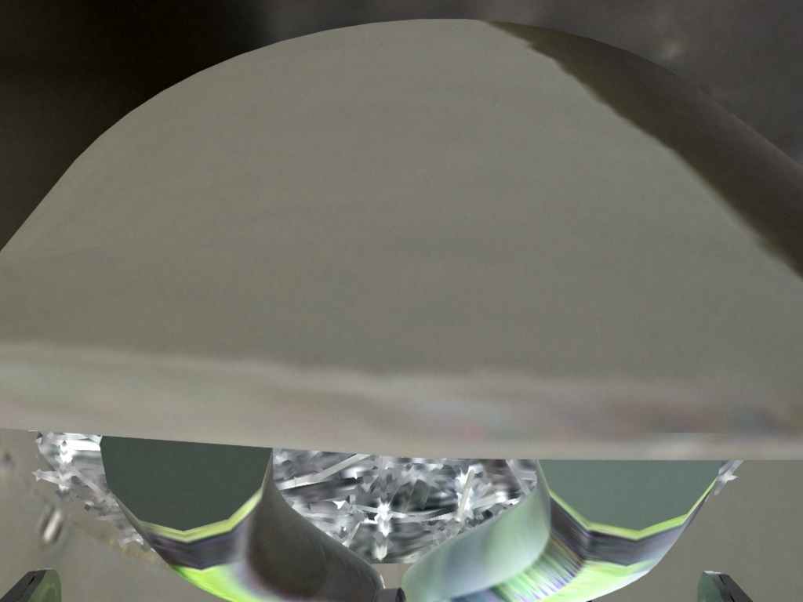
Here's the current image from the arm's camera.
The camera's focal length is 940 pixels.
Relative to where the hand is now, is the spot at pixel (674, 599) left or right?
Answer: right
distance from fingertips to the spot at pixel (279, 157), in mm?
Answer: ~54 millimetres
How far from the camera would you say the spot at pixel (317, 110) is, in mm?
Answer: ~123 millimetres
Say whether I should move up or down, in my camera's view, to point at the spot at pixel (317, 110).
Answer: up
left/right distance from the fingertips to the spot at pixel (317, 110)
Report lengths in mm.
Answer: left 8 millimetres
